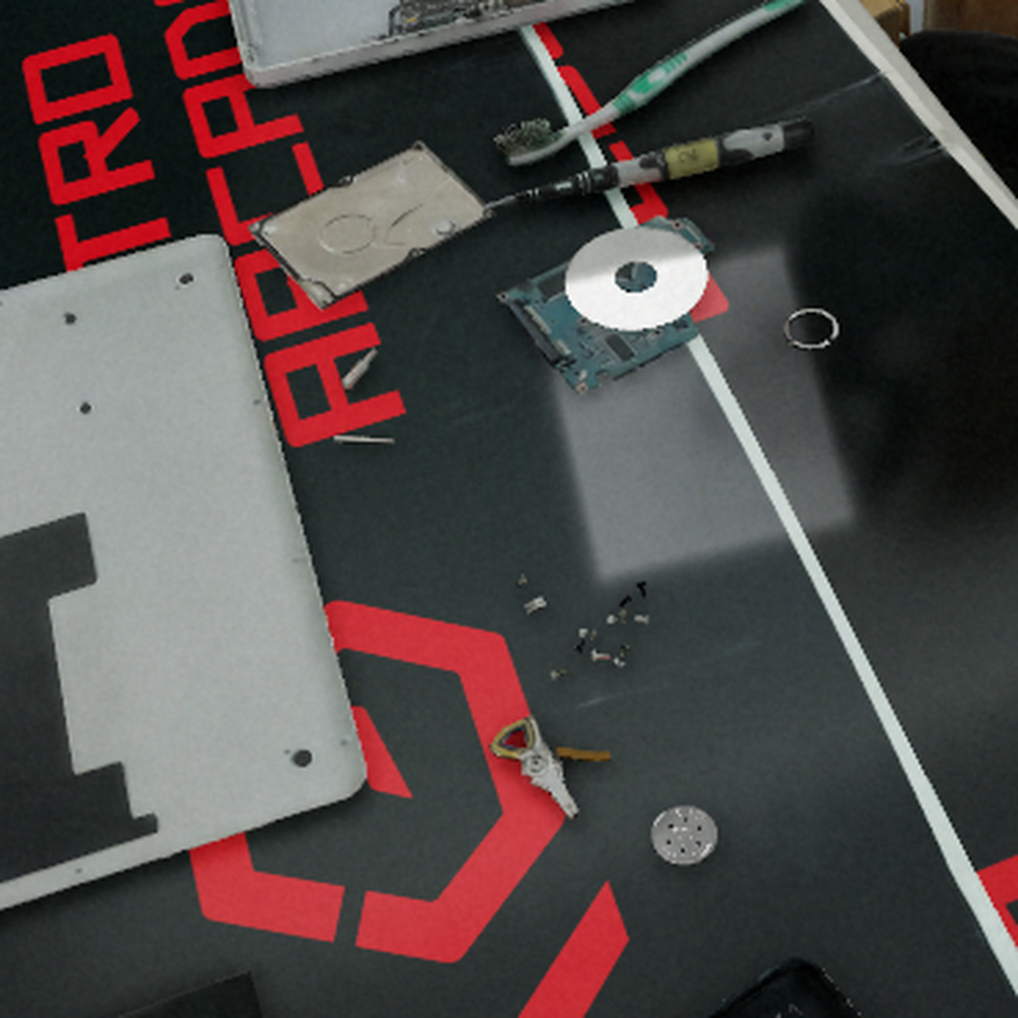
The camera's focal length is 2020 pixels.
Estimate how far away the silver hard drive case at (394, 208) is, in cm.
100.5
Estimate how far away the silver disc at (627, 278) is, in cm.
93.0
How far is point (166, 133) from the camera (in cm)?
102.9
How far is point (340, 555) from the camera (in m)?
0.828
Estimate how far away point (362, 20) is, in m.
1.068
